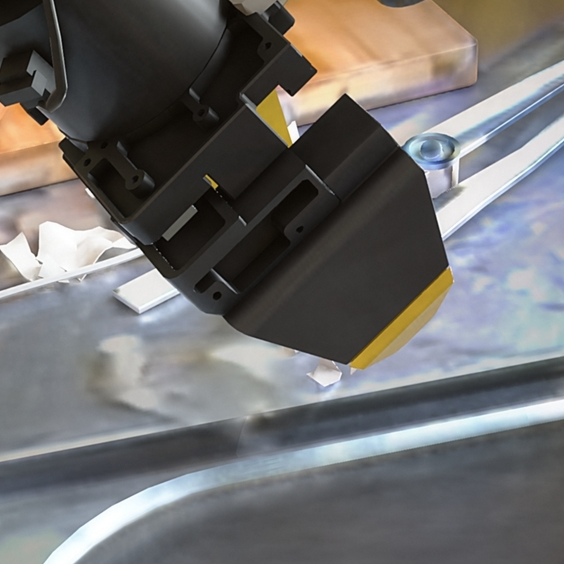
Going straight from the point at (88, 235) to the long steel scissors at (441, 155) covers 12.2 cm.
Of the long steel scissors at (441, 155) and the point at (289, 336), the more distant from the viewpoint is the long steel scissors at (441, 155).
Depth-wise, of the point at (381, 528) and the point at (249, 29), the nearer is the point at (249, 29).
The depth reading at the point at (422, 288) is 60.0 cm.
